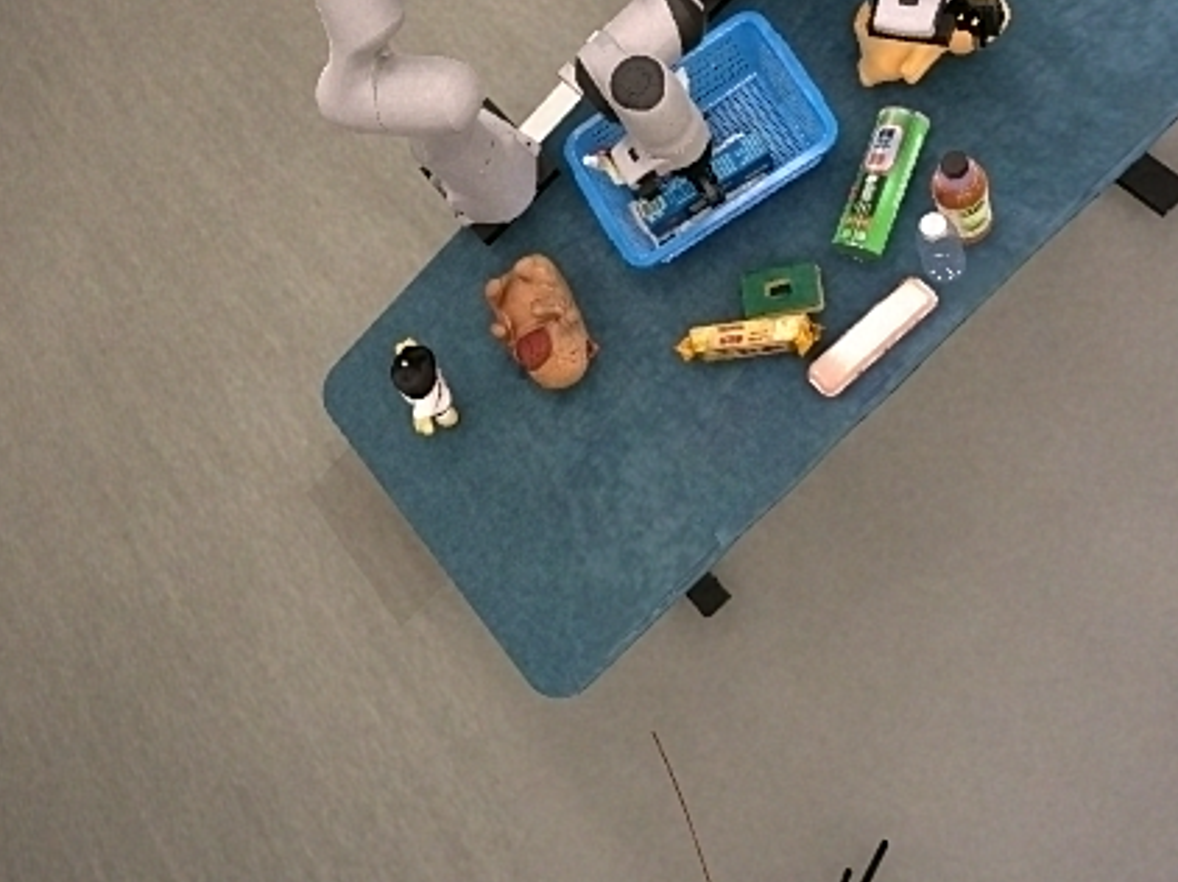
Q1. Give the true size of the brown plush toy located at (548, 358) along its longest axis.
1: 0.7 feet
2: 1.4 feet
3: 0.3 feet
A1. 1

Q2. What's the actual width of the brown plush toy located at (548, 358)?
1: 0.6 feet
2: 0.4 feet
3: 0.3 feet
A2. 2

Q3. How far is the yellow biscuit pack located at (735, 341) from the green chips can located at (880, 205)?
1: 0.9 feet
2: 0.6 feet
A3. 1

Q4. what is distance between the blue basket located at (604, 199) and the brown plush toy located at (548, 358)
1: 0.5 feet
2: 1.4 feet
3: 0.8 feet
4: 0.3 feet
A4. 3

